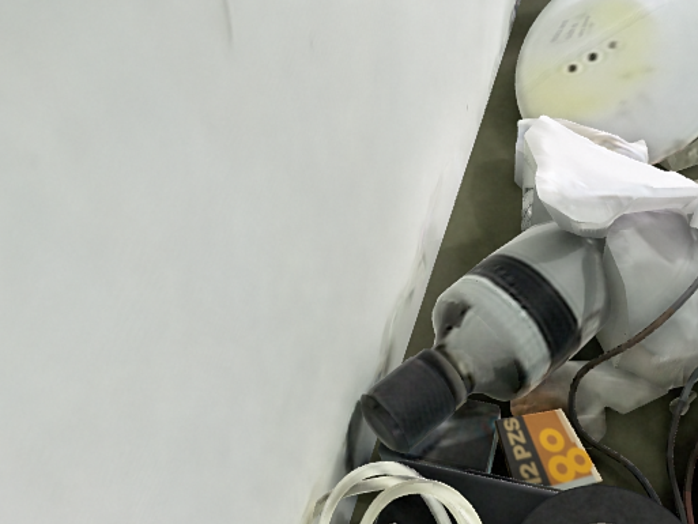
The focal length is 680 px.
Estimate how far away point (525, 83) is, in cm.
51.7
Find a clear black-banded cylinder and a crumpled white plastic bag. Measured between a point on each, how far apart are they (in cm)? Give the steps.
Clear black-banded cylinder: at (504, 332), depth ≈ 33.7 cm
Crumpled white plastic bag: at (679, 227), depth ≈ 36.9 cm
Gap in the image plane ≈ 11.4 cm
Depth gap = 36.9 − 33.7 = 3.2 cm
Total distance = √(gap in the image plane² + depth gap²) = √(11.4² + 3.2²) = 11.8 cm
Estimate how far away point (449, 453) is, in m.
0.350
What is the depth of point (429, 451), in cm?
35.2
